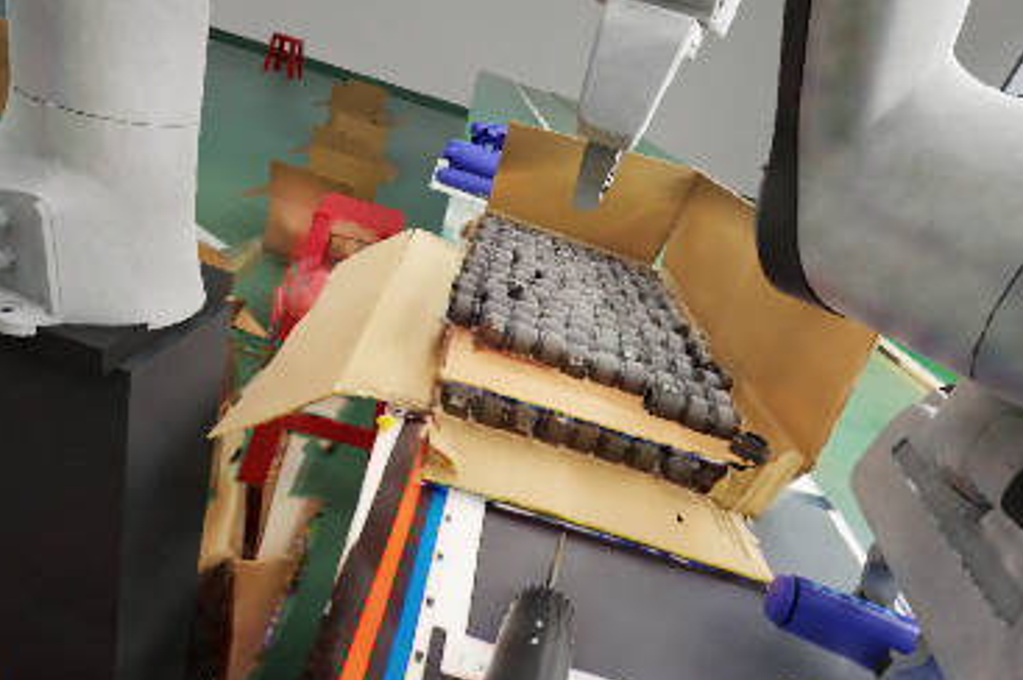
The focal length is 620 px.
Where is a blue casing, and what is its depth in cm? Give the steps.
Location: (845, 622)
Edges: (829, 652), (850, 596)
Span in pixels = √((850 − 829)² + (652 − 596)²) = 60 px
True span ≈ 3.2 cm
Depth = focal length × true span ÷ span in pixels = 620 × 3.2 ÷ 60 = 33.1 cm
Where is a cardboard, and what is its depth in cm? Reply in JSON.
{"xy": [639, 422], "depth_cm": 47.5}
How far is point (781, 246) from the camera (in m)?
0.26
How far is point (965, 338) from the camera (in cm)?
21.0
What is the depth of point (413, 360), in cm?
52.6
